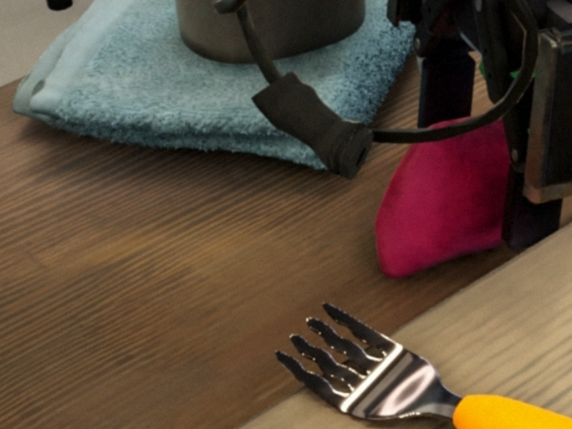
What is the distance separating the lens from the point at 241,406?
0.60 m

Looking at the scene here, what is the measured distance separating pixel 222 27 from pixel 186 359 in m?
0.18

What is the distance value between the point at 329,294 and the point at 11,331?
130 mm

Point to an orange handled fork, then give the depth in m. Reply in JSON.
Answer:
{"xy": [399, 388], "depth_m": 0.403}

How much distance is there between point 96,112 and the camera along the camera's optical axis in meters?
0.72

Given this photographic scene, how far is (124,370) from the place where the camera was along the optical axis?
2.034 ft

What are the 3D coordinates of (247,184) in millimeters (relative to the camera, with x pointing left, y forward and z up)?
(17, 713, 14)

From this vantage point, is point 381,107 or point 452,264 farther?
point 381,107

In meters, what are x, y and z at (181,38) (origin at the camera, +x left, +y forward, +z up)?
(0.050, 0.764, 0.085)

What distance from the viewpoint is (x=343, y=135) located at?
0.50 metres

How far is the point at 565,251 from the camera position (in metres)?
0.45

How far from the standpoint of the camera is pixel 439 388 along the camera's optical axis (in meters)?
0.40

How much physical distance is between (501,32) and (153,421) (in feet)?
0.64

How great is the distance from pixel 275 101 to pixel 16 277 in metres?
0.21

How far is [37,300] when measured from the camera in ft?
2.17

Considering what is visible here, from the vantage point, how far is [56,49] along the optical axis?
77.3cm

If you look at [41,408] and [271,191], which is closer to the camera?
[41,408]

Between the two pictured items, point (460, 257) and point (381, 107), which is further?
point (381, 107)
